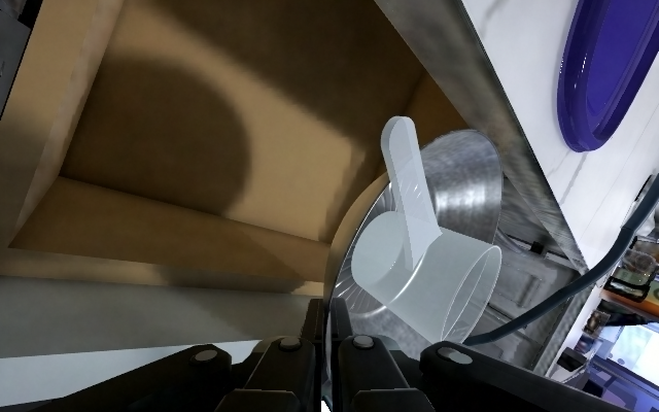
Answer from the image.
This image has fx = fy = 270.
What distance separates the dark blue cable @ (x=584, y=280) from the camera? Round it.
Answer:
22 centimeters
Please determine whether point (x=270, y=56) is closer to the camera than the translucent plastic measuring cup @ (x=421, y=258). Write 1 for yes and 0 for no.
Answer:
0
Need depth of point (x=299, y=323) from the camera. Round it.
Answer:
17 centimeters
